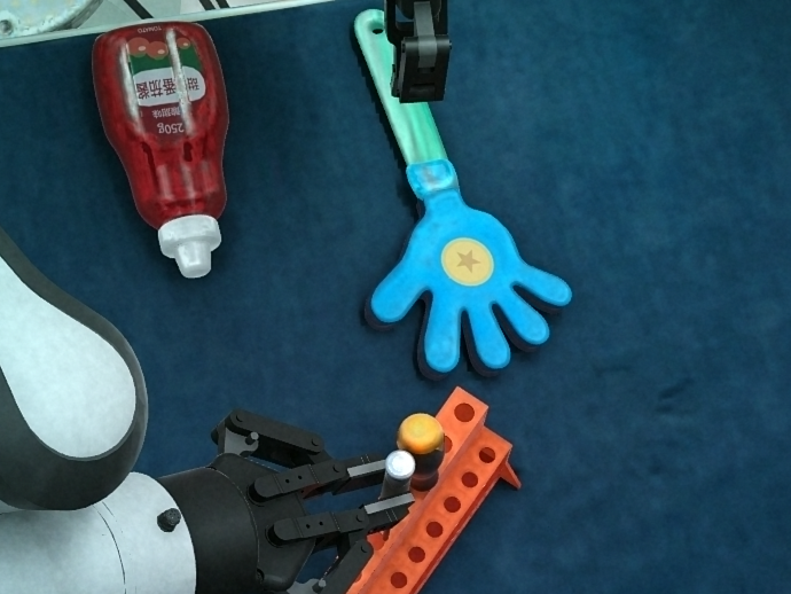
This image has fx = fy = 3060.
how long the red ketchup bottle located at [181, 96] is?
1) 0.03 meters
2) 0.06 meters
3) 0.14 meters
3
Across, is the red ketchup bottle located at [181, 96] bigger than 0.2 meters?
1) No
2) Yes
1
